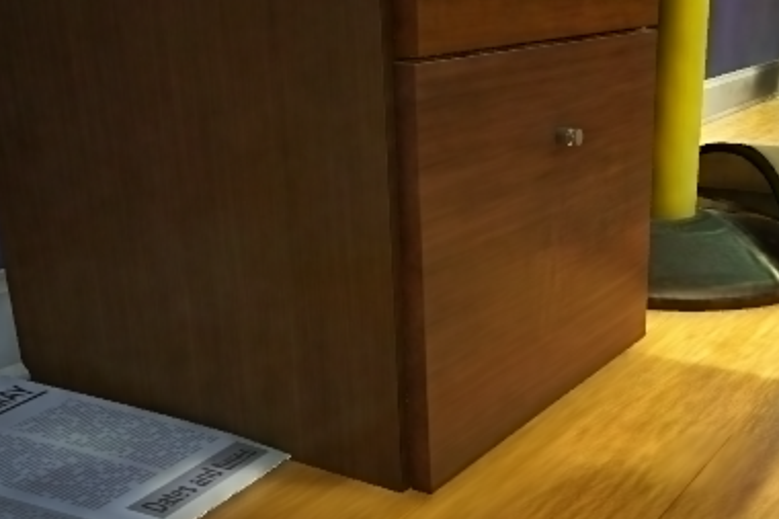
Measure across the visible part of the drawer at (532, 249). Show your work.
Real size ~ 26.7 cm
Opposite edges: (524, 45), (540, 413)
Size in the image = sqrt((540 - 524)**2 + (413 - 45)**2) = 368 px
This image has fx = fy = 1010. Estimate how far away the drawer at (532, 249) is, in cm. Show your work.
Depth = focal length * real size / size in the image = 1010 * 26.7 / 368 = 73.3 cm
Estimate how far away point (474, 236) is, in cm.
63.8
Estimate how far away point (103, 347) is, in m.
0.773
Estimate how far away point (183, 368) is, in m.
0.729
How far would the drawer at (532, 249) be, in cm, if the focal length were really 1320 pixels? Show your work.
Depth = focal length * real size / size in the image = 1320 * 26.7 / 368 = 95.8 cm
